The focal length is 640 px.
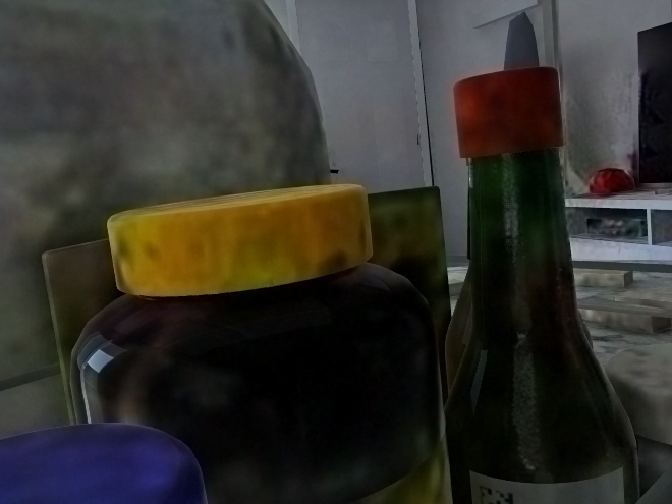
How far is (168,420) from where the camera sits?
106 mm

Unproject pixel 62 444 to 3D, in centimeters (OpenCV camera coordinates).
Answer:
(-3.3, 2.3, 7.6)

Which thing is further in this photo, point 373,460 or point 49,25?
point 49,25

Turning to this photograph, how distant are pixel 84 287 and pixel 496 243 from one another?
0.330 ft

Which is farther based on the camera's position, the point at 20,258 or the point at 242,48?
the point at 242,48

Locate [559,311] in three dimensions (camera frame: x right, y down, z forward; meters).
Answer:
(0.053, 0.014, 0.152)

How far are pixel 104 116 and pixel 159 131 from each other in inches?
0.62

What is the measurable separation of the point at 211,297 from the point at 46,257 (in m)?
0.057

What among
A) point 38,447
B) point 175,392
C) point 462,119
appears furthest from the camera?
point 462,119

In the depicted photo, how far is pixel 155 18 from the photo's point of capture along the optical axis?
0.570 ft

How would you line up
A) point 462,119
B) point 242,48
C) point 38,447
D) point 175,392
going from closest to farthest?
point 38,447
point 175,392
point 462,119
point 242,48

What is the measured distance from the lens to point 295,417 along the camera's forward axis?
106mm

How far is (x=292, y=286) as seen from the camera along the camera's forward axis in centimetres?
12.0

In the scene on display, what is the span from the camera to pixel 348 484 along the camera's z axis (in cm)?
11.1

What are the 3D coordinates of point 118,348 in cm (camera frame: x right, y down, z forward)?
(-3.9, 1.7, 11.3)

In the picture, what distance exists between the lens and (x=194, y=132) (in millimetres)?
181

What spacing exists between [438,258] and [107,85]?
12.7 centimetres

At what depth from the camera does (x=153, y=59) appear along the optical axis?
173 mm

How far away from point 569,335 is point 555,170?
0.039 m

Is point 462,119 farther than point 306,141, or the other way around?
point 306,141

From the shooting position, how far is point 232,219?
0.112 metres

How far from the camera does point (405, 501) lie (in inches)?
4.66

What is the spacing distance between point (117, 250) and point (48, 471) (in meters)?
0.061
